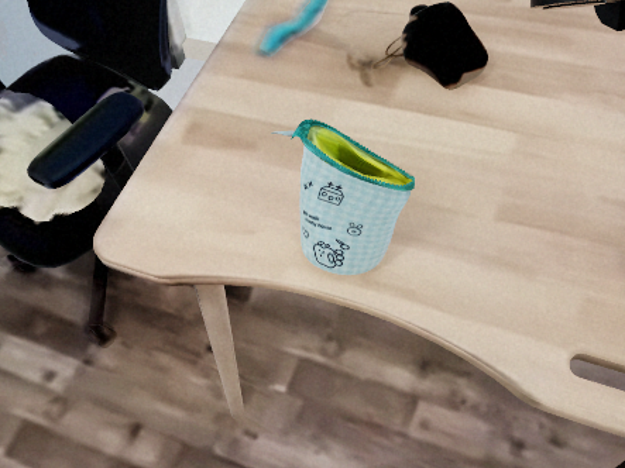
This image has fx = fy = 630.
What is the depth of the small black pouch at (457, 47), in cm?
99.8
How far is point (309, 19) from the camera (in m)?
1.07
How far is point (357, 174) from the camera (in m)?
0.68
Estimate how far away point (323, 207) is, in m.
0.74
